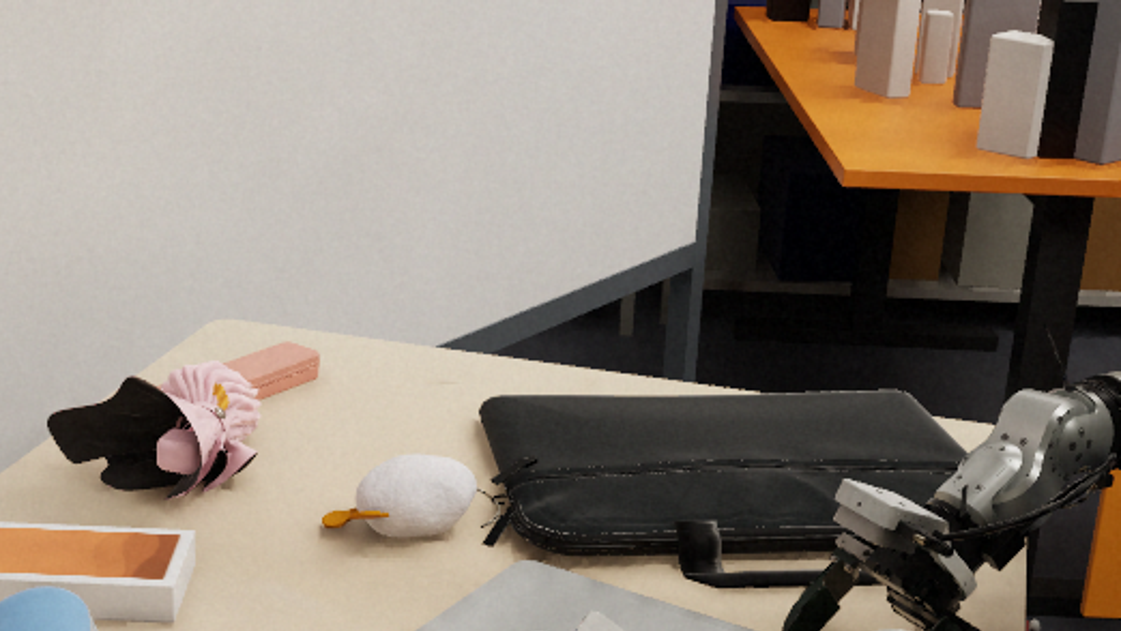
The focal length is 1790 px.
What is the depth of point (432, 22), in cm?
222.2
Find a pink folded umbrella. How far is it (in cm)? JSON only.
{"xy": [209, 432], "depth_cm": 139.6}
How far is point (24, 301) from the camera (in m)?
1.805
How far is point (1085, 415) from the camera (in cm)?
119.1
